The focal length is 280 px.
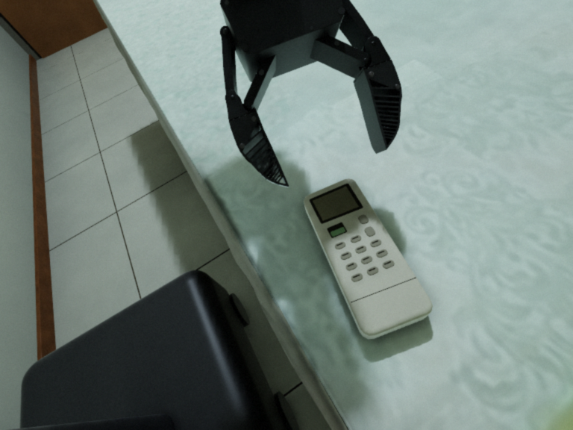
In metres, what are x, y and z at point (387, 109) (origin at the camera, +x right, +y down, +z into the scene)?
(0.078, -0.081, 0.216)

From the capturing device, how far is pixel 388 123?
0.212m

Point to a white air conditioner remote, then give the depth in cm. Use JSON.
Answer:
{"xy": [343, 216], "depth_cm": 25.8}

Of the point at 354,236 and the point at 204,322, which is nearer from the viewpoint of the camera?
the point at 354,236

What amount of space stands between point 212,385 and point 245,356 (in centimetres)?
9.1

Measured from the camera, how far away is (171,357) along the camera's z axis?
58.1 centimetres

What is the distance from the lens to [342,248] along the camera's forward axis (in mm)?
241

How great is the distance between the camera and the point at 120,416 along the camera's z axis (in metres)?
0.542

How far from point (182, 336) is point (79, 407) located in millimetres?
235

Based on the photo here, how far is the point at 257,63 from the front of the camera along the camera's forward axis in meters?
0.208

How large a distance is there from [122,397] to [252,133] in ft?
2.050

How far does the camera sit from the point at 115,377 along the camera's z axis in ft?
1.912

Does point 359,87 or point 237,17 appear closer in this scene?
point 237,17

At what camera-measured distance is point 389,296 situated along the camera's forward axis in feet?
0.698

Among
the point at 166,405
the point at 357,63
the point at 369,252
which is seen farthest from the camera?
the point at 166,405

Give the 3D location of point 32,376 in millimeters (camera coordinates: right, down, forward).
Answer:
(-560, 356, 620)

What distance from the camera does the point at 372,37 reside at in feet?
0.678

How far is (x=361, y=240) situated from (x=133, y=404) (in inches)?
23.20
